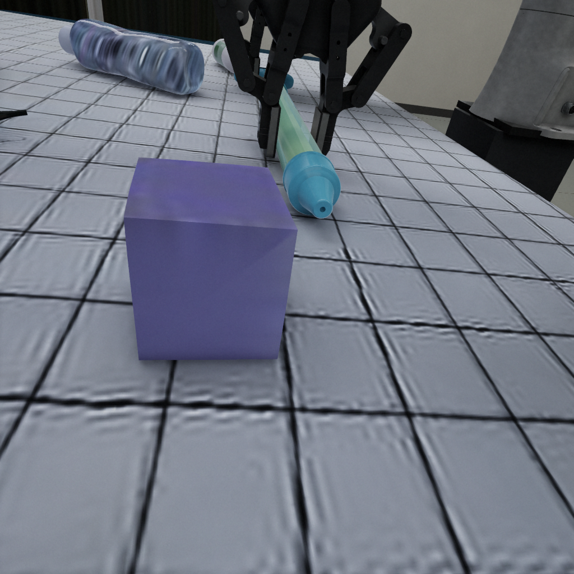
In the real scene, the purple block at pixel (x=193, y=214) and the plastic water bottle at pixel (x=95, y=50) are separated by 18.6 inches, point to point.
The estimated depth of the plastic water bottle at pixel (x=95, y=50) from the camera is 18.7 inches.
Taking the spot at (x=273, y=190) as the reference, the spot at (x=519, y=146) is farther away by 18.5 inches.
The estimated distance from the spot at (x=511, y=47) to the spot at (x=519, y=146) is 5.4 inches.
